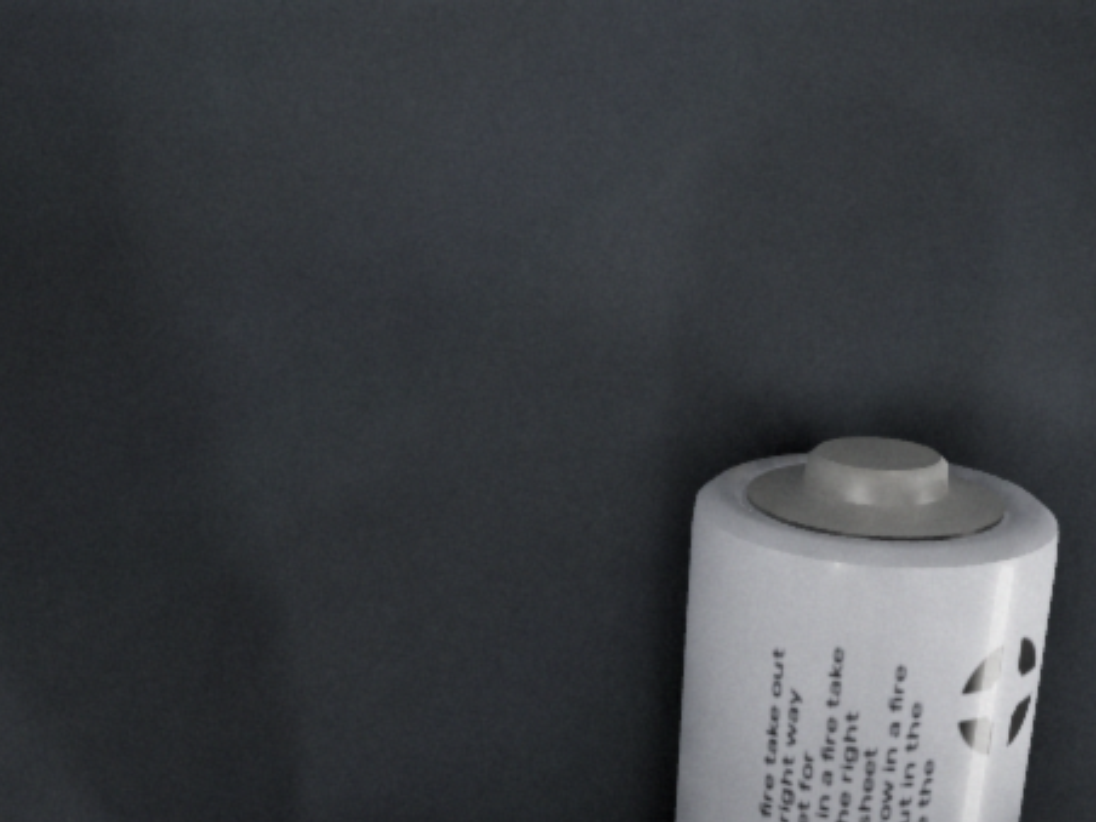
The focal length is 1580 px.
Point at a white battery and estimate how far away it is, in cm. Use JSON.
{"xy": [862, 561], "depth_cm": 5.7}
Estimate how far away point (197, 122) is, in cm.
6.3
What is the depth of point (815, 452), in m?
0.063
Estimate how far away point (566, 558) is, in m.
0.071
